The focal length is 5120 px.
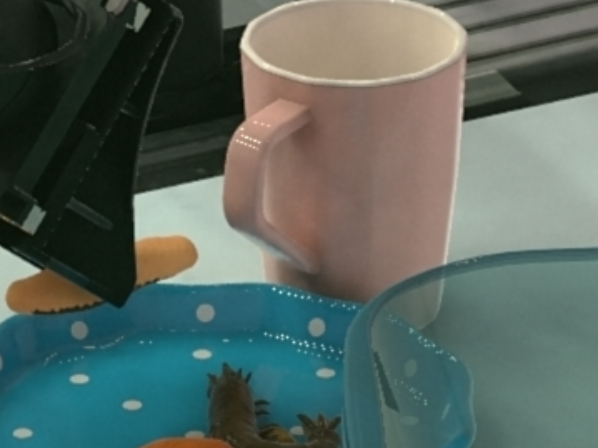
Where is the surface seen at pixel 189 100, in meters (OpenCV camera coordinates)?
(-0.045, -0.051, 2.099)

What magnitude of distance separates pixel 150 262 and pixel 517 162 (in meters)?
0.267

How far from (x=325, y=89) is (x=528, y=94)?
11.51 inches

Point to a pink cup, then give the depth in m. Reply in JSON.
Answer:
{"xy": [332, 74], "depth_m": 1.951}

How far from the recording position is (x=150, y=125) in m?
2.095

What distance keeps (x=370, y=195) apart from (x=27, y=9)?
19.7cm

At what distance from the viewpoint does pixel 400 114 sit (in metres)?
1.878

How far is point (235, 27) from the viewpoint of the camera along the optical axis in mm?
2182

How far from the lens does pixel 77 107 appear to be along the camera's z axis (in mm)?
1753

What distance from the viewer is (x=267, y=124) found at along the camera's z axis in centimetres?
186.3

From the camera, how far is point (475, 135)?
2.097 meters

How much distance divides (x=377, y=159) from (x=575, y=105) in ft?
0.841

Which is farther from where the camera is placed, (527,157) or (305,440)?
(527,157)

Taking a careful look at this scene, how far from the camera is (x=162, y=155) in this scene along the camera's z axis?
2083 mm

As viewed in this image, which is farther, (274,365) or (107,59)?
(274,365)

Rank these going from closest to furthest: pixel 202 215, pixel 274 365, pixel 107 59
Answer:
1. pixel 107 59
2. pixel 274 365
3. pixel 202 215

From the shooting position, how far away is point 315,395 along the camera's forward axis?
1.868 metres

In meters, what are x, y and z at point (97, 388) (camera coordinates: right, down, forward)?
(-0.074, 0.060, 1.873)
